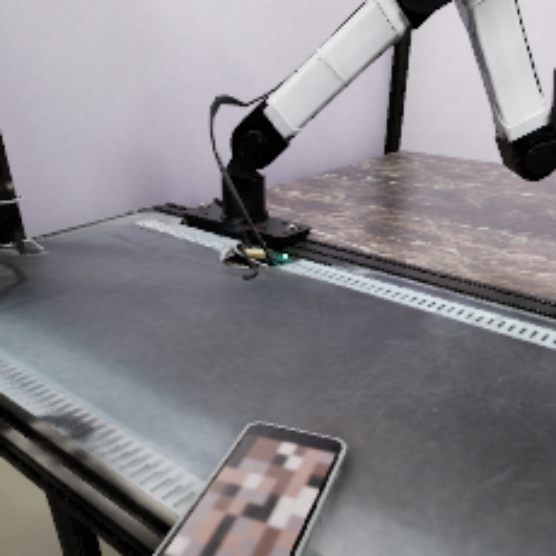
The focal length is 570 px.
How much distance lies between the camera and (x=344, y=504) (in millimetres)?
339

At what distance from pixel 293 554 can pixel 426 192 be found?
3.009 feet

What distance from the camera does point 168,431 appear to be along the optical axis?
16.16 inches

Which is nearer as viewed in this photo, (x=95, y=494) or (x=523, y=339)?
(x=95, y=494)

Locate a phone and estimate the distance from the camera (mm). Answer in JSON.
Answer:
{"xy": [267, 535], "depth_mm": 300}

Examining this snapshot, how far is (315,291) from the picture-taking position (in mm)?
661

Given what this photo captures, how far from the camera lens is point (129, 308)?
61.7 cm

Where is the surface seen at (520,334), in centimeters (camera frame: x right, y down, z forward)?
(23.8, 5.8, 55.8)

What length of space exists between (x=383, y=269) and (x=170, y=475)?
0.45 metres

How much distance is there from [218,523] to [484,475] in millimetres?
182

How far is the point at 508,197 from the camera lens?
1079 millimetres

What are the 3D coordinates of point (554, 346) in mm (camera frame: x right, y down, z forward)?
(261, 67, 535)

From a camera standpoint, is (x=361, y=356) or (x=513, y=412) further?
(x=361, y=356)

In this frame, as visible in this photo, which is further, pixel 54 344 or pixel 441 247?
pixel 441 247

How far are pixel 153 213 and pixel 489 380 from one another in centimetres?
63.7

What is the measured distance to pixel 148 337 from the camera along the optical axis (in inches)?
21.79

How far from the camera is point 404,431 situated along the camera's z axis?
0.41 meters

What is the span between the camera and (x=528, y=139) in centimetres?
78.0
